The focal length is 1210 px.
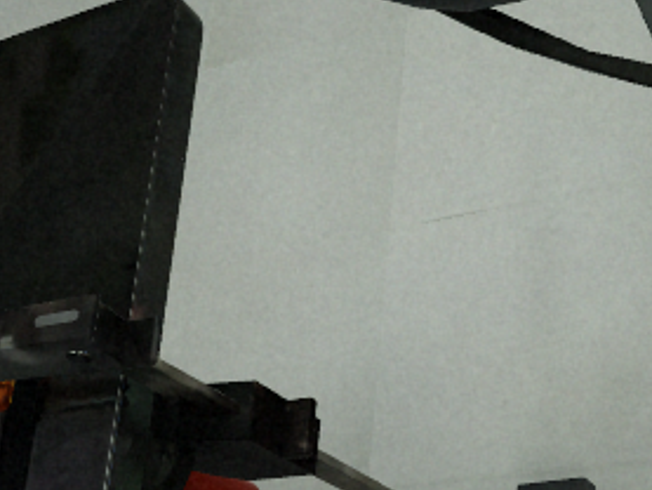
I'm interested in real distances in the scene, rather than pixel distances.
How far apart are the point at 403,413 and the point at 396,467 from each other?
58mm

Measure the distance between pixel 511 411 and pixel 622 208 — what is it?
23.4 cm

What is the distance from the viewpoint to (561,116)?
1.29m

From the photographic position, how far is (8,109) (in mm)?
548

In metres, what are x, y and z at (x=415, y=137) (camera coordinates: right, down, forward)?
(0.102, -0.121, 1.390)

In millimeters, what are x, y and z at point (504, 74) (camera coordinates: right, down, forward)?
(200, -190, 1364)

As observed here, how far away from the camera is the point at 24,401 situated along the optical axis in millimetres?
452

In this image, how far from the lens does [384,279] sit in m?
1.32

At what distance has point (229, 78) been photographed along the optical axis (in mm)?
1604

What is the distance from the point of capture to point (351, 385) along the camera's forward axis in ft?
4.18

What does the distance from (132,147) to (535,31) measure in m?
0.25

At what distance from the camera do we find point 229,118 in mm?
1569

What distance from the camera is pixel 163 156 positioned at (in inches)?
19.18

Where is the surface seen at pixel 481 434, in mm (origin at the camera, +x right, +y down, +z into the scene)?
(151, 184, 1164)

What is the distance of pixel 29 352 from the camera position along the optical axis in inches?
16.06
